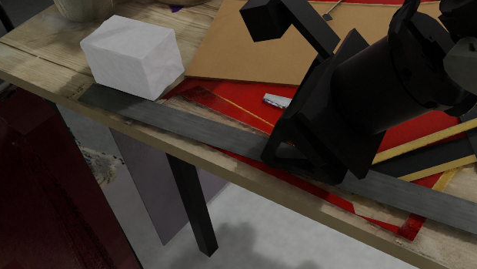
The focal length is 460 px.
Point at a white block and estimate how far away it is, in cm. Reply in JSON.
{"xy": [122, 41], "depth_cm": 46.5}
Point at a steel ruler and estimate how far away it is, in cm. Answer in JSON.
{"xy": [456, 213], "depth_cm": 35.4}
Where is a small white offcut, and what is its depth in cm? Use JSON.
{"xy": [279, 100], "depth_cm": 45.9}
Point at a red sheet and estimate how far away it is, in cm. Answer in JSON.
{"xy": [220, 100], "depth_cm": 47.2}
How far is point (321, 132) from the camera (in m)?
0.30
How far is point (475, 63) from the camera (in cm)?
22.0
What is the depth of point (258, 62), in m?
0.50
